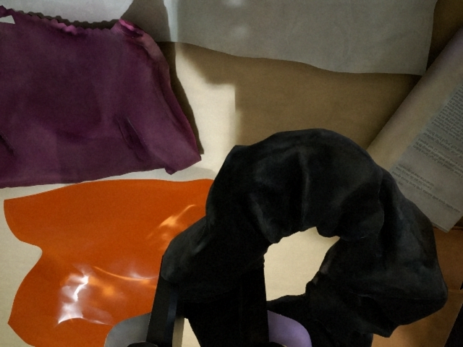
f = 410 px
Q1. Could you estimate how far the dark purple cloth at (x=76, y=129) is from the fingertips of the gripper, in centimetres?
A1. 11.3 cm

